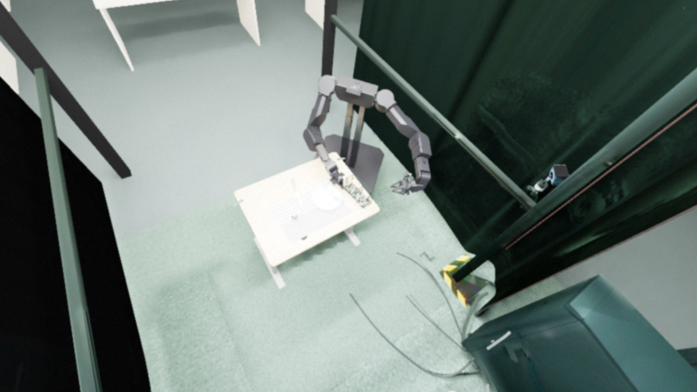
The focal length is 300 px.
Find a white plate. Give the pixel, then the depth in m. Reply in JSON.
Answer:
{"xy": [320, 194], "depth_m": 2.053}

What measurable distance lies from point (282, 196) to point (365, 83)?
3.093 feet

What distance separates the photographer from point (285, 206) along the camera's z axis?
1974mm

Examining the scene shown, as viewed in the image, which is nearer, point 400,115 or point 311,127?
point 400,115

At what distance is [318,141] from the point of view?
204.6 centimetres

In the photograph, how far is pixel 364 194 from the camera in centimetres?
204.9

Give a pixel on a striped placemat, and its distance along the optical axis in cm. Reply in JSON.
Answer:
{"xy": [303, 227], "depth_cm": 190.2}

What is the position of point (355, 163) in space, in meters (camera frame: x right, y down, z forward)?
(0.069, -0.304, 2.782)

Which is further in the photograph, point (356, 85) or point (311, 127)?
point (311, 127)

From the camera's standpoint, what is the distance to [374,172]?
2.745m

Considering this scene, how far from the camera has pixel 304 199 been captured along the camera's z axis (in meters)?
2.018

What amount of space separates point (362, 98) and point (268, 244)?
1106mm

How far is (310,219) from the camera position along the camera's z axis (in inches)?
76.42

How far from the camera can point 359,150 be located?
2880mm

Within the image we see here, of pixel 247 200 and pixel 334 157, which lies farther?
pixel 334 157

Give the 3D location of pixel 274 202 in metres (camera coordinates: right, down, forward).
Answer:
(-0.491, 0.041, 1.984)

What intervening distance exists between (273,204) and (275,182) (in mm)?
184

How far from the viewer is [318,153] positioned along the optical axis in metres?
2.024

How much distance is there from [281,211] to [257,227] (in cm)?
18.1
